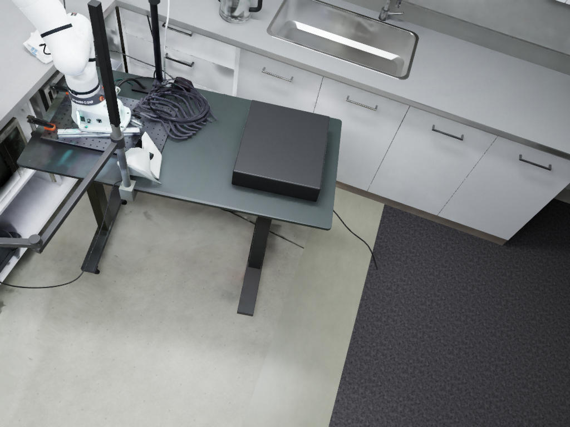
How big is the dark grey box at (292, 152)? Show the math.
Real span ≈ 33.8 cm
Edges: (240, 141), (324, 159)
Span in pixels = √((324 − 240)² + (159 − 141)²) = 86 px
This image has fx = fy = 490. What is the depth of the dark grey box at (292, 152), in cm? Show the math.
Depth = focal length × real span ÷ span in pixels = 490 × 33.8 ÷ 86 = 192.6 cm
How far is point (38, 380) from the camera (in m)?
2.289
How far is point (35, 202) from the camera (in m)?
2.633
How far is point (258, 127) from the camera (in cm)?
196.3
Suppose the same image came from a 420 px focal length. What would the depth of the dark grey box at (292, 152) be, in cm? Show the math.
Depth = focal length × real span ÷ span in pixels = 420 × 33.8 ÷ 86 = 165.1 cm
